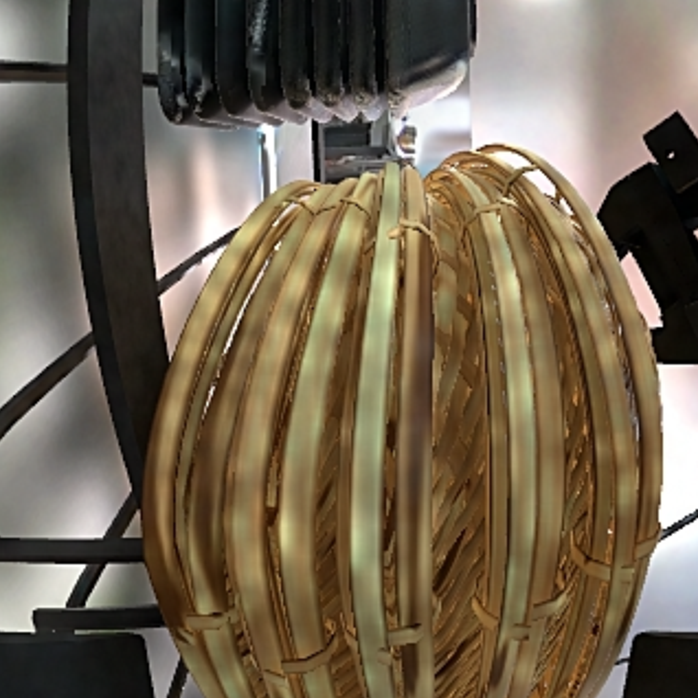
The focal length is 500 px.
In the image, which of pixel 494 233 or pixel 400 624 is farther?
pixel 494 233

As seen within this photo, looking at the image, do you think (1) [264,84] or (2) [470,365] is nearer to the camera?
(2) [470,365]

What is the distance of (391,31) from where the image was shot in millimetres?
108

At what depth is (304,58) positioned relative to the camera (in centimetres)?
11.6

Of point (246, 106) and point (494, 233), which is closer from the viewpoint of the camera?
point (494, 233)

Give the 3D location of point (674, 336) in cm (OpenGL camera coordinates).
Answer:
(10.4, 0.4, -13.7)

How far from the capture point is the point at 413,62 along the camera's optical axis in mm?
115

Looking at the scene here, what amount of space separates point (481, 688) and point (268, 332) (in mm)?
60

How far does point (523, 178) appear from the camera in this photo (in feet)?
0.280

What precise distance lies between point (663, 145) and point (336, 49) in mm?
89

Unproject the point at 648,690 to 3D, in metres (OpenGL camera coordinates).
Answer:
(0.042, -0.050, -0.052)

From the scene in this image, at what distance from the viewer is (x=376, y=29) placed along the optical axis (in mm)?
112

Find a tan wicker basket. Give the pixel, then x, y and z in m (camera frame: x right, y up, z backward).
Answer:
[613, 431], at (0.030, -0.010, -0.051)

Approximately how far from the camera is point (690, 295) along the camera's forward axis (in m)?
0.129

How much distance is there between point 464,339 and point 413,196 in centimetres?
3.0

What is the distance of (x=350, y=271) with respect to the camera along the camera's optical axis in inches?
2.85

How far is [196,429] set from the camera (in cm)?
6.4

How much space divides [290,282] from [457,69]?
93 mm
